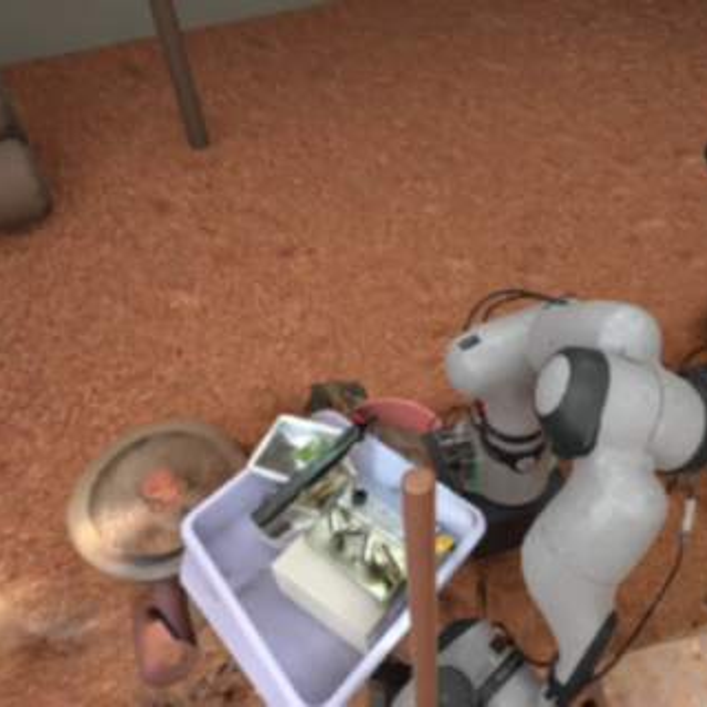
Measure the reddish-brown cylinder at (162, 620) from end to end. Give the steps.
Real size ≈ 17.7 cm
Edge pixels: (156, 583), (173, 684)
Apparent size = √((173 − 156)² + (684 − 583)²) = 102 px
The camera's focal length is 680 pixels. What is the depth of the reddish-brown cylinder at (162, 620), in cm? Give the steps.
Distance = focal length × real size ÷ apparent size = 680 × 17.7 ÷ 102 = 118.0 cm
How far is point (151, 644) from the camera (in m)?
1.187
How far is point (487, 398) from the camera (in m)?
1.037
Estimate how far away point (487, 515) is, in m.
1.258
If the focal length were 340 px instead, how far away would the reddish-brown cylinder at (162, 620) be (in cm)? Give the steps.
Distance = focal length × real size ÷ apparent size = 340 × 17.7 ÷ 102 = 59.0 cm
